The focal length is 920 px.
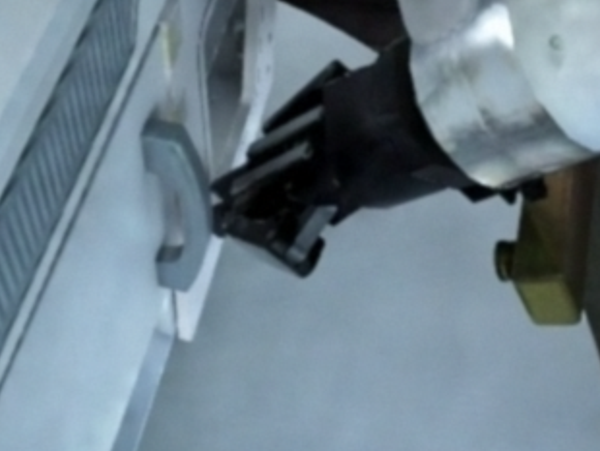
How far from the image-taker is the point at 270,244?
0.445m

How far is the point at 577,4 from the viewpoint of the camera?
353mm

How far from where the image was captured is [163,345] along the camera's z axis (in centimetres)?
61.7

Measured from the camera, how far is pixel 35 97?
0.268 m

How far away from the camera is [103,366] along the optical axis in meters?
0.416

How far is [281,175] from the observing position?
47.5cm

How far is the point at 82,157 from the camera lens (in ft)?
1.050

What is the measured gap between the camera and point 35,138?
0.886ft

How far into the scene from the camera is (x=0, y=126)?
23.8 centimetres
